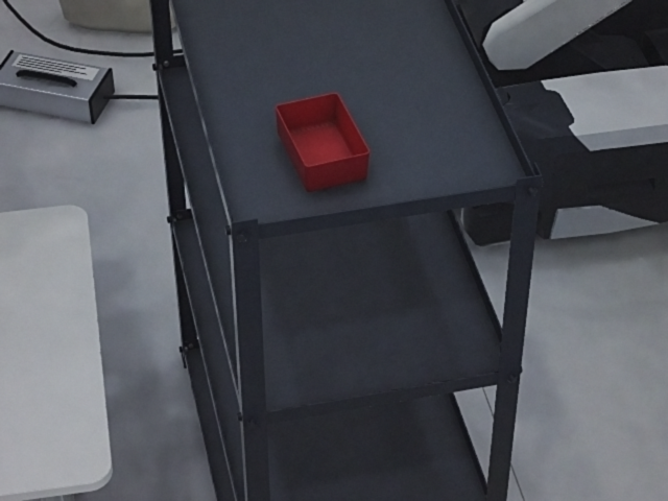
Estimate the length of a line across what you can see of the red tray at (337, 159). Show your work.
True size ~ 9.2 cm
Edge pixels: (290, 157), (355, 124)
Size in the image = sqrt((355 - 290)**2 + (157 - 124)**2) = 73 px
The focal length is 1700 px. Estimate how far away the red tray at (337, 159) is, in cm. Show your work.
Distance = focal length * true size / size in the image = 1700 * 9.2 / 73 = 214.2 cm
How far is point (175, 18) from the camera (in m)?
2.343
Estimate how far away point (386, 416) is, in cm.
274.3
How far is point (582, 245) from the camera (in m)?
3.553
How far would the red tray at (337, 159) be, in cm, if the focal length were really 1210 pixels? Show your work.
Distance = focal length * true size / size in the image = 1210 * 9.2 / 73 = 152.5 cm
